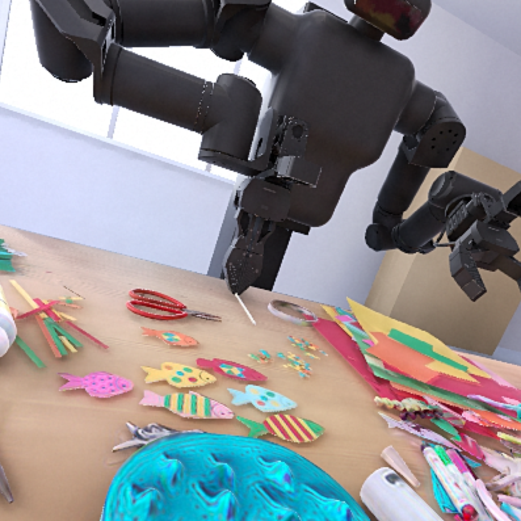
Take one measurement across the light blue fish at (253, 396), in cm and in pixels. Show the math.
True size ≈ 6.5 cm
Endpoints: (229, 391), (295, 407)
Apparent size = sqrt((295 - 229)^2 + (407 - 391)^2) = 68 px
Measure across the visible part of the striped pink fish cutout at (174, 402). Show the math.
True size ≈ 7.4 cm
Endpoints: (141, 399), (229, 408)
Apparent size = sqrt((229 - 141)^2 + (408 - 399)^2) = 88 px
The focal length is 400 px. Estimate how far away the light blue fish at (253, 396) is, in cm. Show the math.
Depth = focal length * true size / apparent size = 400 * 6.5 / 68 = 38.2 cm
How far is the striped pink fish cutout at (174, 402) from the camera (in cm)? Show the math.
Depth = focal length * true size / apparent size = 400 * 7.4 / 88 = 33.6 cm
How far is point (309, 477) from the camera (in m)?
0.249
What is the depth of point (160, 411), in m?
0.312
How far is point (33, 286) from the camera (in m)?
0.452
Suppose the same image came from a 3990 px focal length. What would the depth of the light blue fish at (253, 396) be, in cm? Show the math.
Depth = focal length * true size / apparent size = 3990 * 6.5 / 68 = 381.4 cm
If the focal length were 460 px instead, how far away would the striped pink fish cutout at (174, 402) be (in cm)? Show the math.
Depth = focal length * true size / apparent size = 460 * 7.4 / 88 = 38.7 cm
